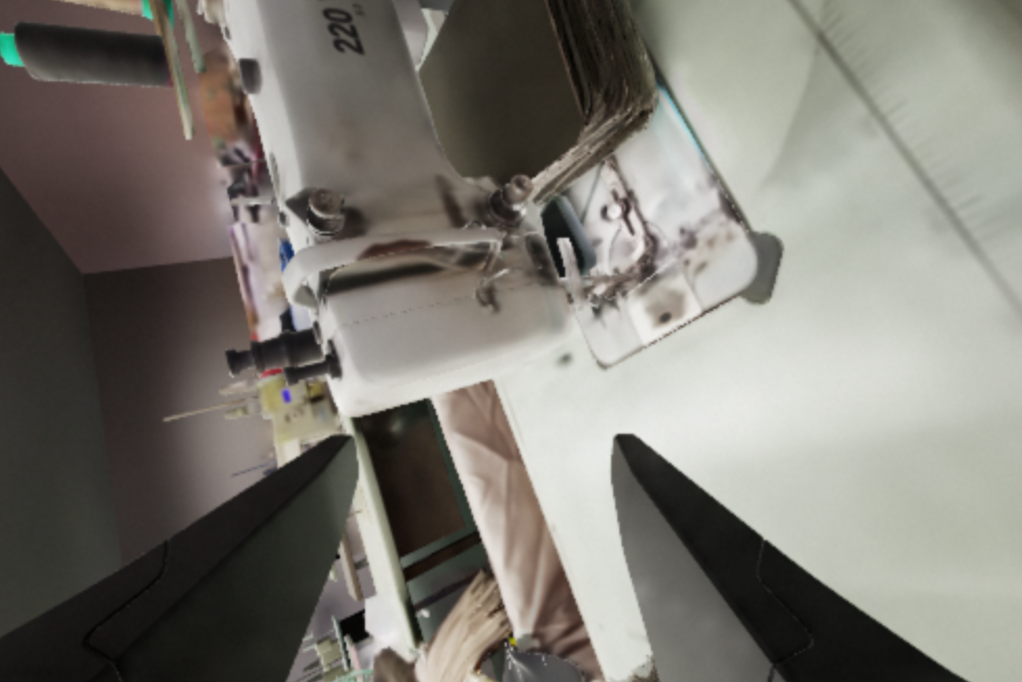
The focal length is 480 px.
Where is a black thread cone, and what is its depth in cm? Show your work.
Location: (76, 57)
Edges: (82, 83), (87, 27)
Size in pixels = sqrt((87 - 82)^2 + (83 - 27)^2) = 56 px
True size ≈ 4.9 cm
Depth = focal length * true size / size in pixels = 480 * 4.9 / 56 = 42.0 cm
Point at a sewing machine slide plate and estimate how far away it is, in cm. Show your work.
Location: (668, 303)
Edges: (647, 279), (674, 327)
Size in pixels = sqrt((674 - 647)^2 + (327 - 279)^2) = 55 px
True size ≈ 3.9 cm
Depth = focal length * true size / size in pixels = 480 * 3.9 / 55 = 34.0 cm
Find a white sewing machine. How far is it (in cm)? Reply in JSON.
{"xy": [357, 144], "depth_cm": 24.2}
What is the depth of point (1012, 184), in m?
0.18
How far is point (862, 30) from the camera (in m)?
0.21
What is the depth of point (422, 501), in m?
1.83
